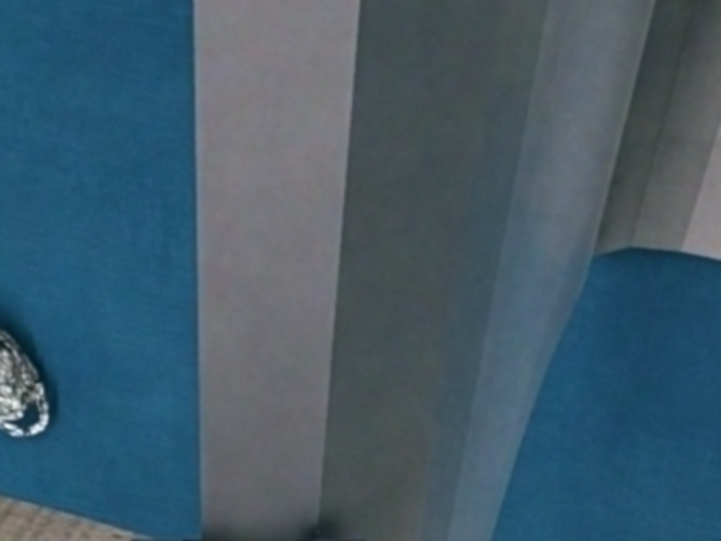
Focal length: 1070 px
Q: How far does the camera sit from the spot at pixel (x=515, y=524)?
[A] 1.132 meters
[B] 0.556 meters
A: [B]
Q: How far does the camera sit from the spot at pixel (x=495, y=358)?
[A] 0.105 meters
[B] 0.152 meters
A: [B]
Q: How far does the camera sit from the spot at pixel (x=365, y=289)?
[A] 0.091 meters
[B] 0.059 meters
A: [A]
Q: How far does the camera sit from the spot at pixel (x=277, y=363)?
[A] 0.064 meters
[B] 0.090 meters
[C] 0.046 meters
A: [B]
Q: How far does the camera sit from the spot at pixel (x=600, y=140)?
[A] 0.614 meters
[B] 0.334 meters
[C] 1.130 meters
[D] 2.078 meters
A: [B]
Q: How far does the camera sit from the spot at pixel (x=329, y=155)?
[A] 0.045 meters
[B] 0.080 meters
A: [B]
